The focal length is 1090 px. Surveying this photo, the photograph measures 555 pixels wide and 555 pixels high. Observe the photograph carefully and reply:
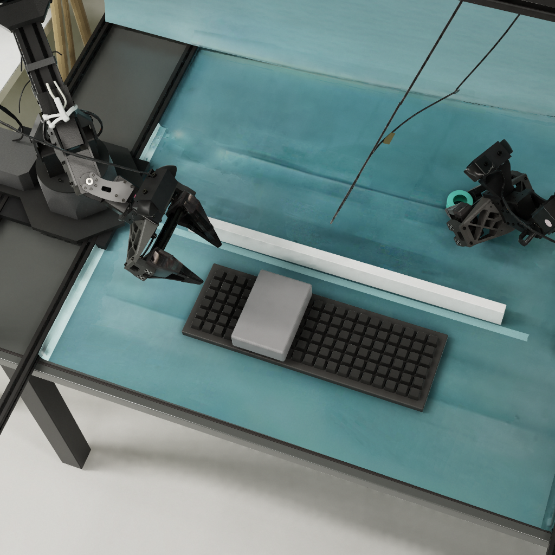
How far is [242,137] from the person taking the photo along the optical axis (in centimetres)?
193.3

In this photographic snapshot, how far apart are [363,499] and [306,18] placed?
3.415 feet

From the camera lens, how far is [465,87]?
1.924 m

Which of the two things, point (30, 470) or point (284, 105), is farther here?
point (30, 470)

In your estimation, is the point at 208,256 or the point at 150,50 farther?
the point at 150,50

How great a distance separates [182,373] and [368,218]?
1.352ft

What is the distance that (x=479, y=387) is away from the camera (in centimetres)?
167.0

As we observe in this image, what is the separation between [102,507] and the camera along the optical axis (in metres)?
2.368

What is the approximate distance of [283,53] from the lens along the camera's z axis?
1.987 m

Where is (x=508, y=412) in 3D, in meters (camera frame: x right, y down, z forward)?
(0.350, 0.204, 1.648)

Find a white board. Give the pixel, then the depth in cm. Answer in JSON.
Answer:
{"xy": [378, 278], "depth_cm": 173.6}

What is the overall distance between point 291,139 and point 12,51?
0.587 m

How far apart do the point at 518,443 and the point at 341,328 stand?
322mm

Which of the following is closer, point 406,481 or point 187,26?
point 406,481

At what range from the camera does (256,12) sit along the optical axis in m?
1.941

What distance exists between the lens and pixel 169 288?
70.32 inches

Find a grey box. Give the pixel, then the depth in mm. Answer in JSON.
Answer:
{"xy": [273, 316], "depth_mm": 1690}

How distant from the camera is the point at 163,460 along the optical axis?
241.5 cm

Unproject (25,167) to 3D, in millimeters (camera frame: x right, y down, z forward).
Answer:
(-426, -187, 1839)

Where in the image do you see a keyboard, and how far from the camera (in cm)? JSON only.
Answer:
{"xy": [335, 341], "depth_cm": 170.6}
